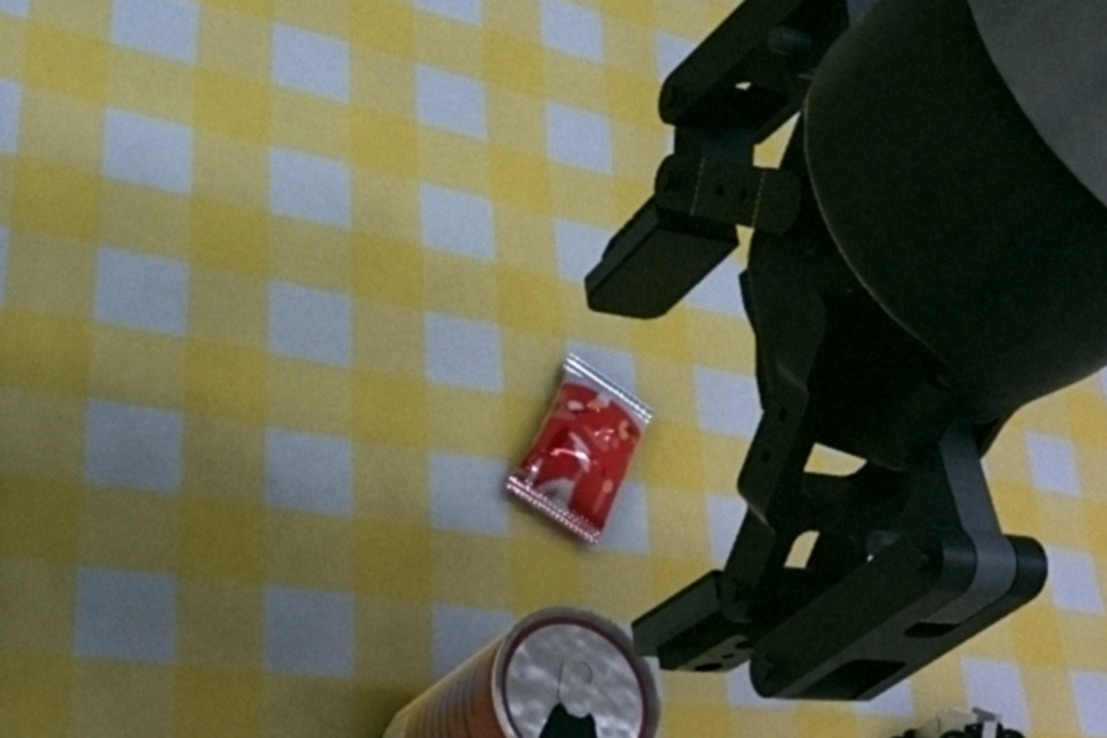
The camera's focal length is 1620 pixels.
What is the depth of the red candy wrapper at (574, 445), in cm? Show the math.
Actual size: about 3.3 cm
Opposite edges: (540, 429), (625, 470)
Apparent size = sqrt((625 - 540)^2 + (470 - 429)^2) = 94 px
Depth = focal length * actual size / apparent size = 1620 * 3.3 / 94 = 56.9 cm
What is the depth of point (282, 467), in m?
0.513
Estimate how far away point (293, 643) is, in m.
0.490
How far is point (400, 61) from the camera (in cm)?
60.4
